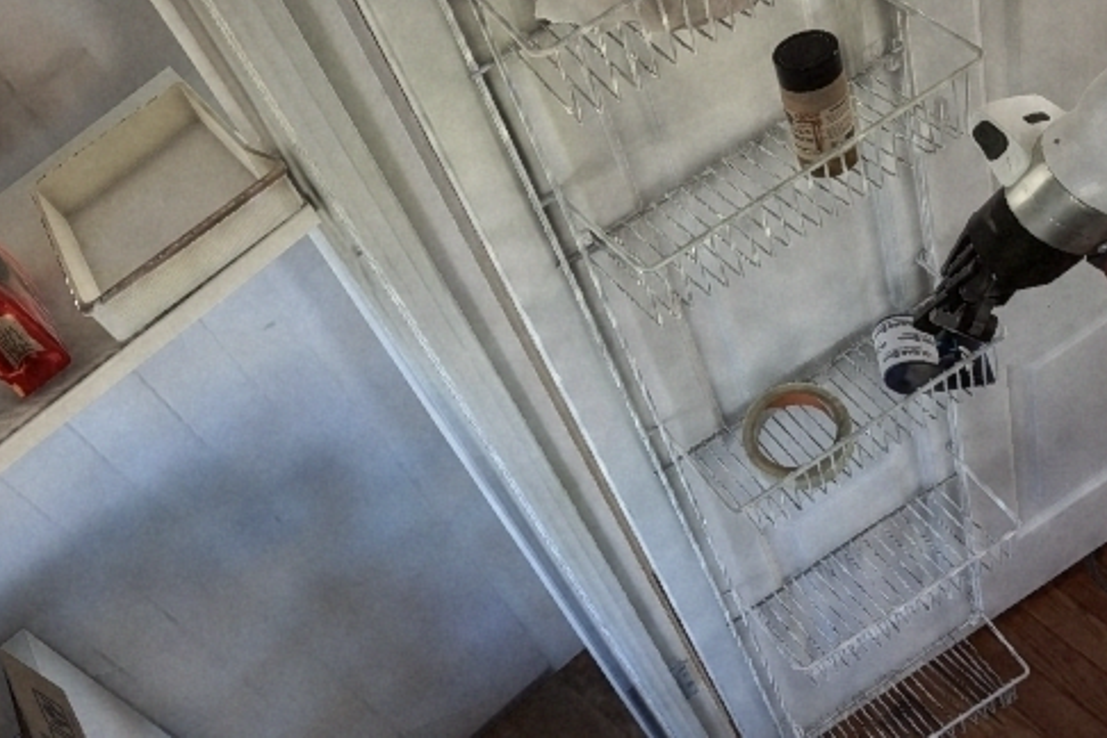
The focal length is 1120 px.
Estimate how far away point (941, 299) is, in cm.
91.7
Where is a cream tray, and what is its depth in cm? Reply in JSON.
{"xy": [115, 308], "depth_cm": 75.8}
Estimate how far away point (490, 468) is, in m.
1.053
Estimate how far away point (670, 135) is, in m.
0.847
